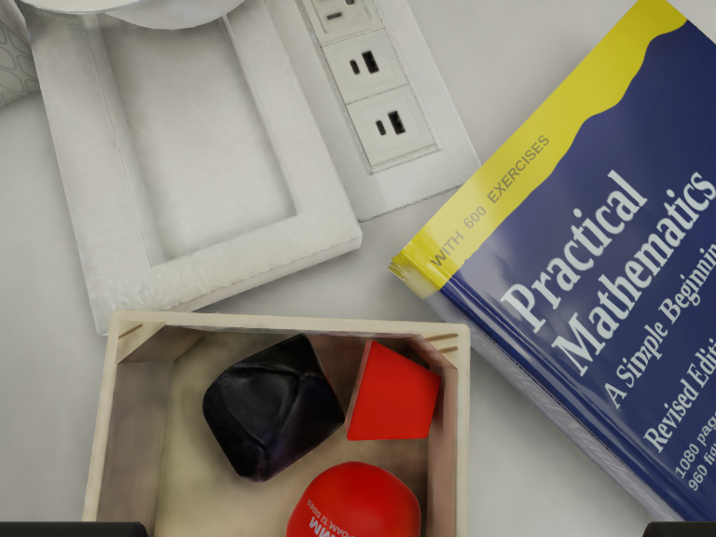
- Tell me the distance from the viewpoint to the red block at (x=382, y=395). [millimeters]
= 187
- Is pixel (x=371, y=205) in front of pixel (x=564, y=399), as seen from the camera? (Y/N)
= N
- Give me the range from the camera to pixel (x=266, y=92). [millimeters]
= 224
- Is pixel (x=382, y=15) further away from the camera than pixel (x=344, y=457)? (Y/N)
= Y
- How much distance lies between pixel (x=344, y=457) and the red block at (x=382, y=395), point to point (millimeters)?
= 51
